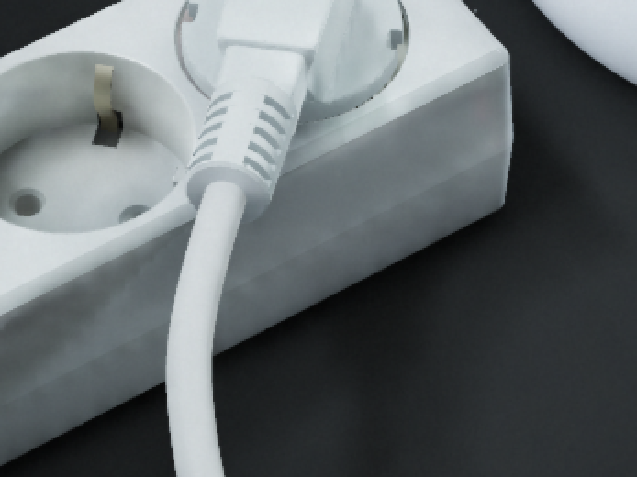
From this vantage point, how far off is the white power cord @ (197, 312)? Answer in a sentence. In this image, the depth of the white power cord @ (197, 312) is roughly 524 mm.
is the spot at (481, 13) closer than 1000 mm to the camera Yes
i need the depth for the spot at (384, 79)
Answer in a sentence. Seen from the camera, the spot at (384, 79) lies at a depth of 582 mm.
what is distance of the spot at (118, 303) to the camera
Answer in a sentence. The camera is separated from the spot at (118, 303) by 570 mm.
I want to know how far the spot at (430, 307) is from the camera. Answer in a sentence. The spot at (430, 307) sits 604 mm from the camera.
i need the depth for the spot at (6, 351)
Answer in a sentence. From the viewpoint of this photo, the spot at (6, 351) is 562 mm away.
